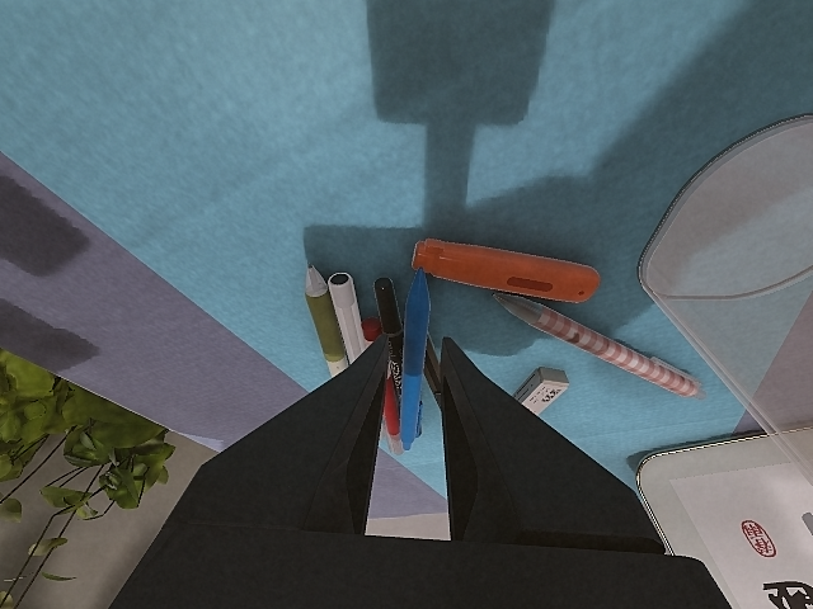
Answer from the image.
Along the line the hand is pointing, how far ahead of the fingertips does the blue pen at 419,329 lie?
To be level with the blue pen at 419,329, the gripper must still advance 1 cm.
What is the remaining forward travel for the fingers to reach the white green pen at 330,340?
Ignoring sideways offset, the white green pen at 330,340 is ahead of the fingertips along the tool axis by 2 cm.
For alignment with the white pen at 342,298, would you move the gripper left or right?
To line up with the white pen at 342,298, the gripper must shift left.
